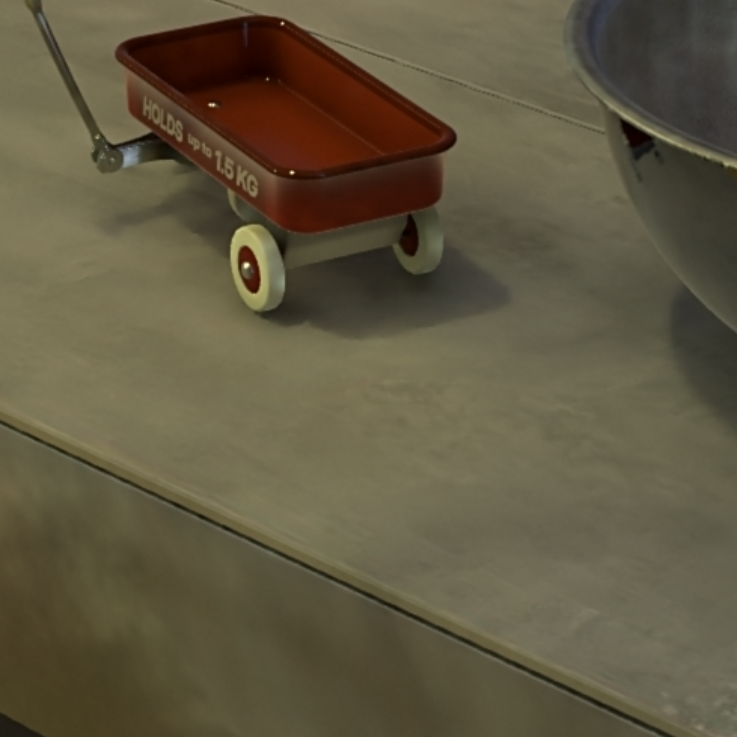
lens-to-red toy wagon located at 353,143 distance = 89.1 centimeters
distance from camera to the spot at 559,300 = 87.0 centimeters
the spot at 442,621 distance from lens = 73.4 centimeters
camera depth of the spot at 74,611 = 82.4 centimeters
camera-to-spot at 229,534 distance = 77.3 centimeters
the spot at 249,278 observed depth = 85.8 centimeters
